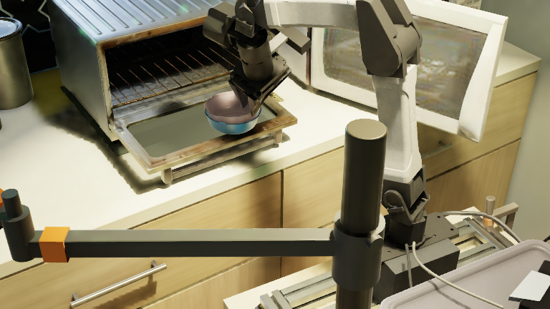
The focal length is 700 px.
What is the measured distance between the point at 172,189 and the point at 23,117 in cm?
45.7

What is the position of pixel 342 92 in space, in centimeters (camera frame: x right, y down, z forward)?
(15.8, -14.5, 163.2)

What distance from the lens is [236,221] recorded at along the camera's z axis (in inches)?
59.05

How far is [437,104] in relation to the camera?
4.906ft

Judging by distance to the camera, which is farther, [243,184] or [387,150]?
[243,184]

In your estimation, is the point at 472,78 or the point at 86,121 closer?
the point at 472,78

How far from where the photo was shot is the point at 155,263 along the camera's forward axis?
1.41 metres

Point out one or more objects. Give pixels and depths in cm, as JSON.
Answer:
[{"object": "blue dish", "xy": [247, 126], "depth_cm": 140.2}]

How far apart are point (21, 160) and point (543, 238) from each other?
4.812 ft

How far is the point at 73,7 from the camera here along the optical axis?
1.48 meters

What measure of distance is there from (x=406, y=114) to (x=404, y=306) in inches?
11.88

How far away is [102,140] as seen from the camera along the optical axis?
152.6 cm

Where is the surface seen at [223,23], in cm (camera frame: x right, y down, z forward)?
(-9.1, -23.4, 124.2)

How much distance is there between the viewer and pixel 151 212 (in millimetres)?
1349

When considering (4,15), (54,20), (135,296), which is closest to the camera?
(135,296)

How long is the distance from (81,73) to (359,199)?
1015 mm

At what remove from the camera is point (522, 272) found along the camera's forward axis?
1133mm

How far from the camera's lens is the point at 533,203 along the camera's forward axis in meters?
2.04
